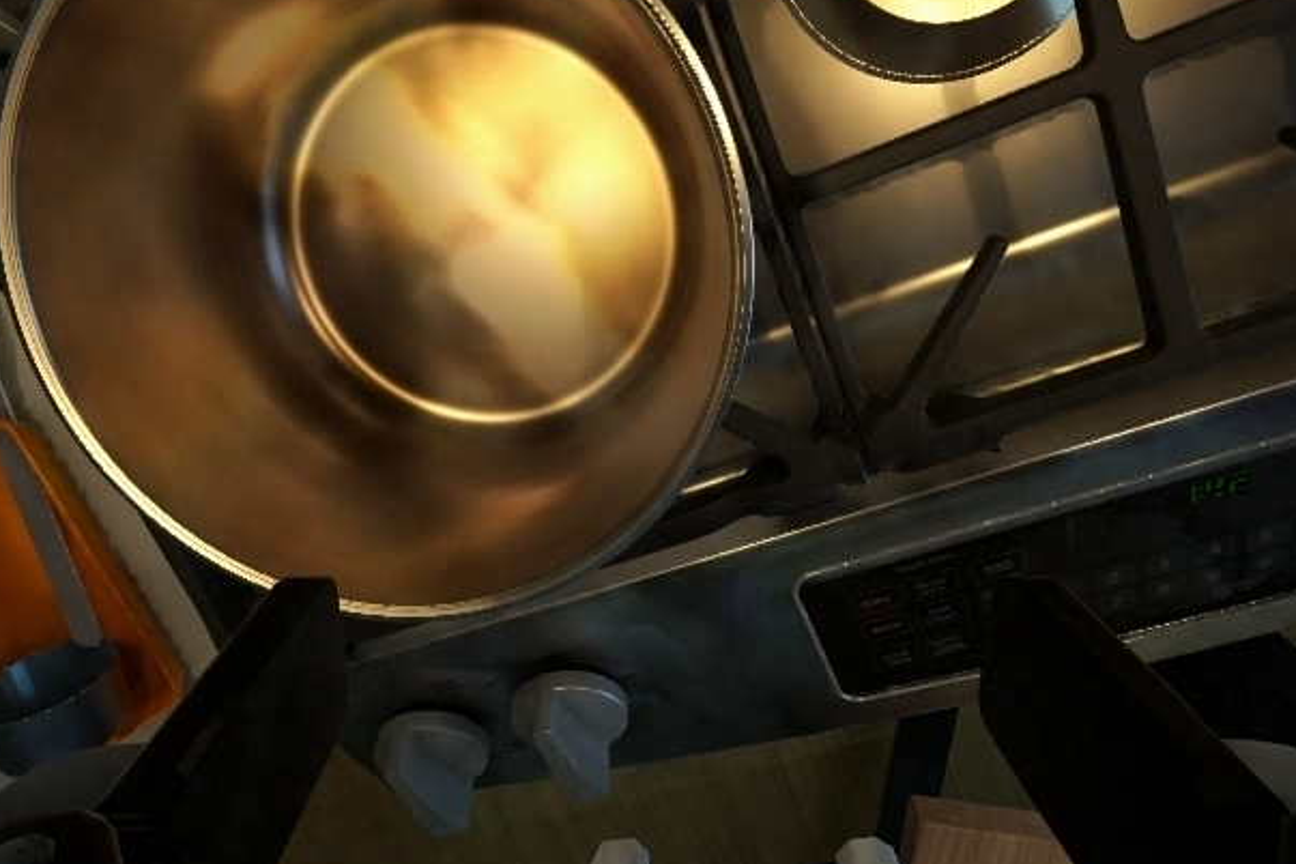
The width across the range knob seen at <441, 768> works out to 50 millimetres.
The direct distance between the stainless steel pot seen at <329, 312> and the range knob seen at <441, 768> works out to 213 millimetres.
The stainless steel pot is at a depth of 282 millimetres.
